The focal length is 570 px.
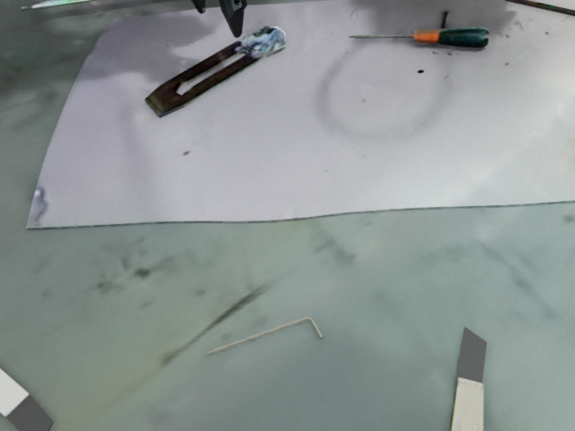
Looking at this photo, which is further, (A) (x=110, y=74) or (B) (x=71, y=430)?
(A) (x=110, y=74)

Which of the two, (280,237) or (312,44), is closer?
(280,237)

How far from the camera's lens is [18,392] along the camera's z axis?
0.396m

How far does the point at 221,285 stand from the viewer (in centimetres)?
42.8

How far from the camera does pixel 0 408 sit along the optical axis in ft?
1.282

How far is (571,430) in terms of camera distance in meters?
0.341

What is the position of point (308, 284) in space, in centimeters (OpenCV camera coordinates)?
(1.6, 5.0, 42.0)

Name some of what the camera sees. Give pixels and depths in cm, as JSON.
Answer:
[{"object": "slotted plane blade", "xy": [268, 37], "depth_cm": 58.3}, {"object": "black hex key", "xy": [572, 13], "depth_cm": 55.6}]

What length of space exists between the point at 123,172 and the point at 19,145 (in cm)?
12.1

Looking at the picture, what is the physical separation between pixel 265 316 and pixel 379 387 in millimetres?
92

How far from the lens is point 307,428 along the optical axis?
361 mm

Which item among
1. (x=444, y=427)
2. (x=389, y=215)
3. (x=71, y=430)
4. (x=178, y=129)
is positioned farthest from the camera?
(x=178, y=129)

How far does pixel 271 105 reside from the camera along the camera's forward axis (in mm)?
534

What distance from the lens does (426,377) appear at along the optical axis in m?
0.370

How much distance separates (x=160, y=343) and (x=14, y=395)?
3.90 inches

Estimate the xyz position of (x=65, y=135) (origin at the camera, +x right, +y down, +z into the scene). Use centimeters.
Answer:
(-21.0, -7.6, 54.3)

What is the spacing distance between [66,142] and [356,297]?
31.1 cm

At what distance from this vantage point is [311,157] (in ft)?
1.603
